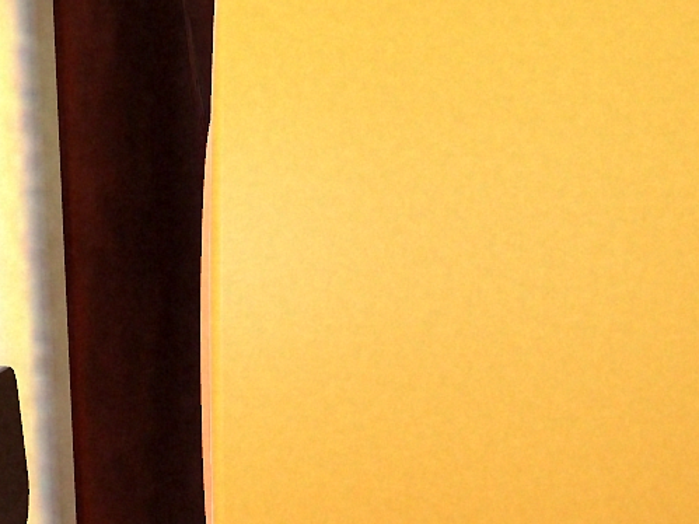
Depth reading at point (668, 72), in centimeters? Leave out the unit.
Answer: 12.4
Depth reading at point (374, 175), in centimeters? Leave out the unit.
Answer: 11.9
Depth reading at point (335, 48), in centimeters? Leave out the unit.
Answer: 12.6
